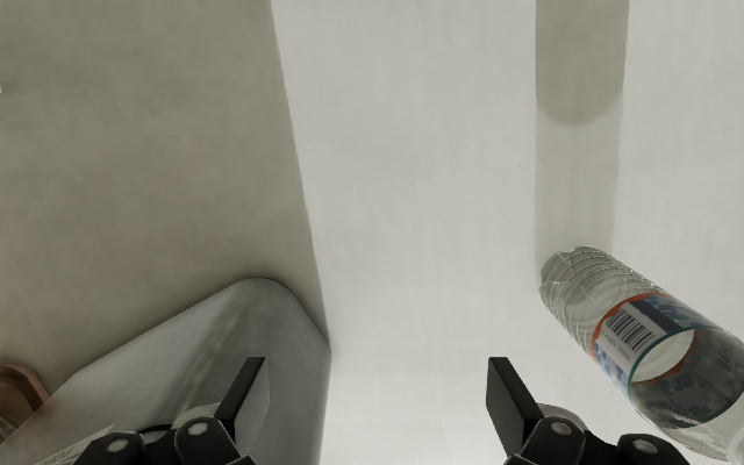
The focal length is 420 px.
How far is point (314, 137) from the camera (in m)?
0.319
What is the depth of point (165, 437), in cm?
11.6
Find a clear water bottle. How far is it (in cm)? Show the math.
Pixel: (616, 324)
Edges: (620, 393), (680, 301)
Size in pixels = √((680 - 620)² + (393 - 301)²) = 110 px
Actual size ≈ 6.5 cm
Depth = focal length × actual size / size in pixels = 420 × 6.5 / 110 = 24.8 cm
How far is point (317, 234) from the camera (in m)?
0.344
